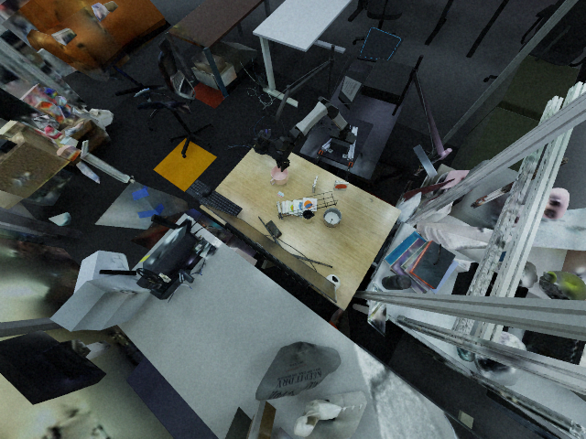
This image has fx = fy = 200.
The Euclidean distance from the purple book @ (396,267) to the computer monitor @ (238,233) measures ninety-two centimetres.
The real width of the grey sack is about twenty-one centimetres.
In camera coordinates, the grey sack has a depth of seventy-nine centimetres.
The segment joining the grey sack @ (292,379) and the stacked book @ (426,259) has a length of ninety-one centimetres.
